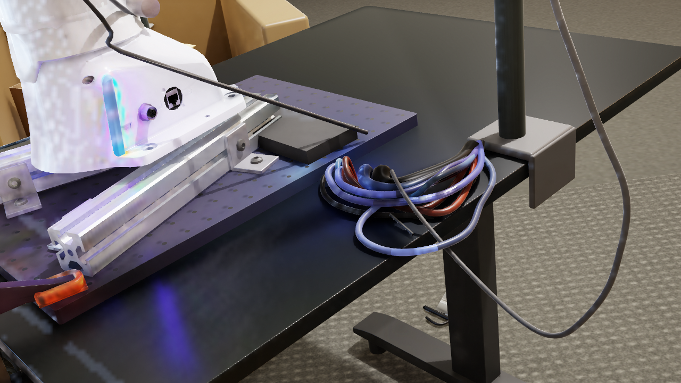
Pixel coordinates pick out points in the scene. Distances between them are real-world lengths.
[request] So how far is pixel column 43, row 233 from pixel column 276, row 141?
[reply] Close to 0.255 m.
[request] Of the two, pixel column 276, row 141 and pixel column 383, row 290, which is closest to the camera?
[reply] It looks like pixel column 276, row 141 is nearer.
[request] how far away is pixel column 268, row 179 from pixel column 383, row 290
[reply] Estimated: 1.131 m.
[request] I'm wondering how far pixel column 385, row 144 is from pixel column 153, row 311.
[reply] 0.342 m
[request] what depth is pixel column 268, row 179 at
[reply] It's about 0.773 m away.
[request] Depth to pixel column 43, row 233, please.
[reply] About 0.733 m from the camera.
